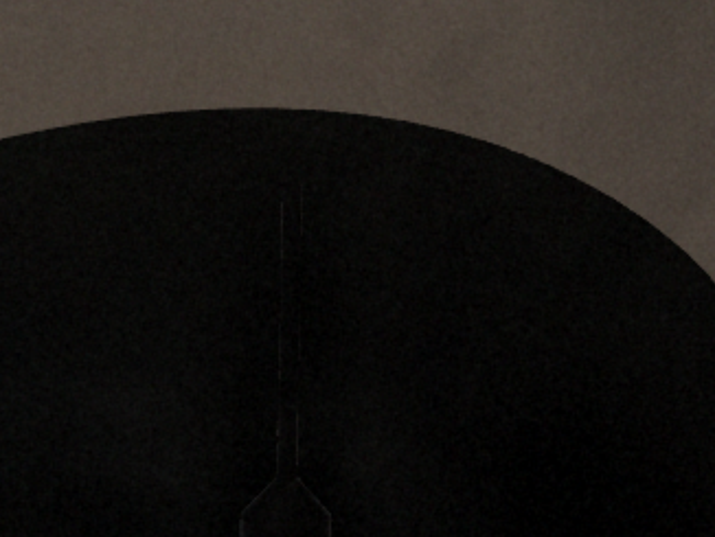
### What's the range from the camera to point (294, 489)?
Roughly 7.8 cm

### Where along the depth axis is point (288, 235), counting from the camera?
Roughly 8.0 cm

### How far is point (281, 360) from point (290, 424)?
Roughly 0.8 cm

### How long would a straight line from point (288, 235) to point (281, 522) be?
Roughly 3.3 cm

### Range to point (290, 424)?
Roughly 7.9 cm

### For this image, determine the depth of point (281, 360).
Roughly 8.0 cm

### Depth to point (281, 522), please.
Roughly 7.5 cm

